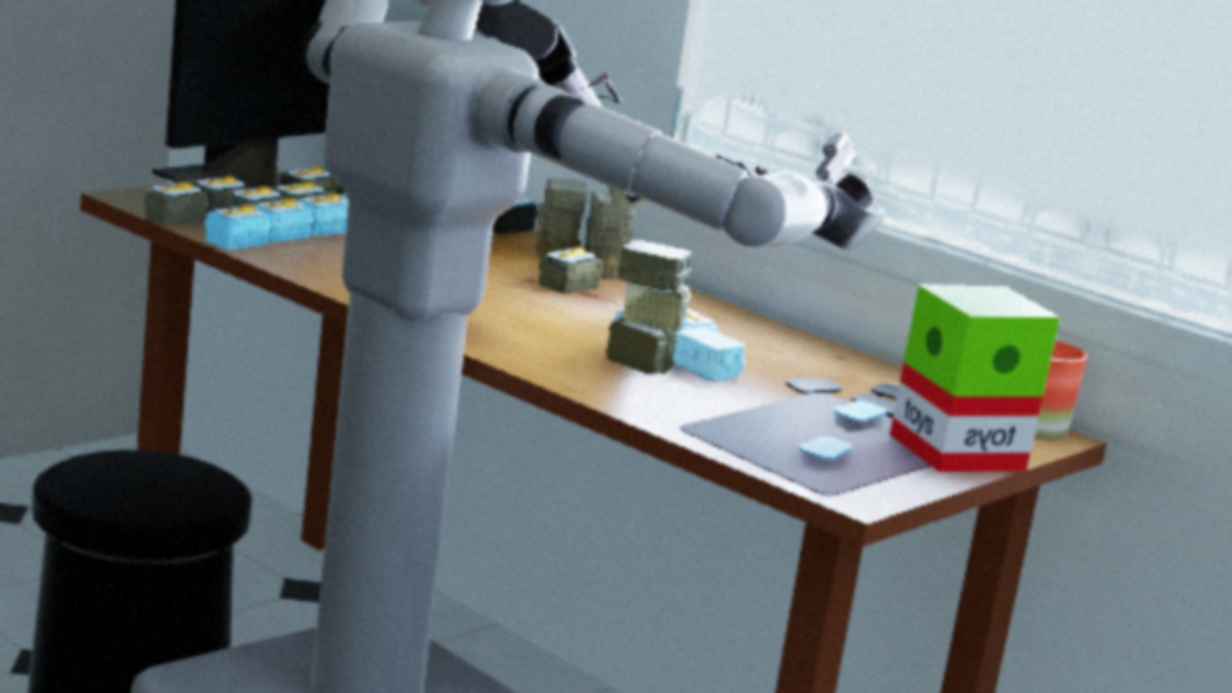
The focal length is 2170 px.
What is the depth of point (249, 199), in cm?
375.1
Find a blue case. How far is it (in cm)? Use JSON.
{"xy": [289, 213], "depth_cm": 370.5}
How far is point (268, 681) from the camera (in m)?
3.289
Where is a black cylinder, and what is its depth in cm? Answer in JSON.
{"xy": [159, 598], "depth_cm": 338.9}
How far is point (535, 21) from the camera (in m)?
3.202
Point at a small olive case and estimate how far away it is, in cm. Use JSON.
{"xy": [637, 257], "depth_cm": 320.9}
